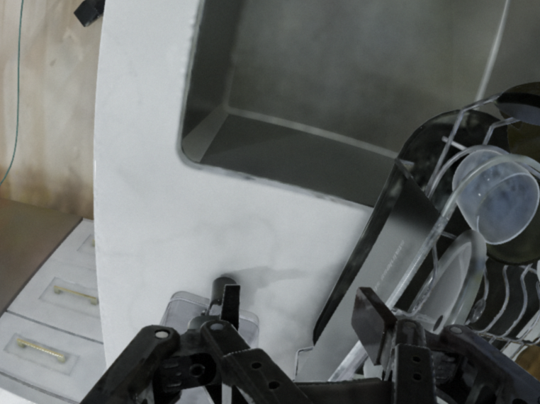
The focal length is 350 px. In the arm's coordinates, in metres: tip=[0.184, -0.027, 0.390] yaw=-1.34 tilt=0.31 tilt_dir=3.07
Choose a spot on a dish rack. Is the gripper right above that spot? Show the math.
Dish rack: at (398, 251)
Going straight down, the gripper lands at: (285, 118)
Gap right in the picture ≈ 0.071 m
Gap up in the picture ≈ -0.003 m
Picture right, in the arm's axes = (cos(yaw), sin(yaw)) = (cos(-1.34), sin(-1.34)) = (0.229, -0.973)
Picture up, in the arm's axes = (-sin(yaw), cos(yaw)) = (0.973, 0.229)
Move = gap right × picture right + gap up × picture up = 0.071 × (0.229, -0.973) + (-0.003) × (0.973, 0.229) = (0.013, -0.070) m
New position = tip + move = (0.184, -0.027) + (0.013, -0.070) = (0.197, -0.097) m
Length of the move = √(0.013² + (-0.070)²) = 0.071 m
Lined up (within 0.02 m)? 0.071 ≥ 0.02, so no
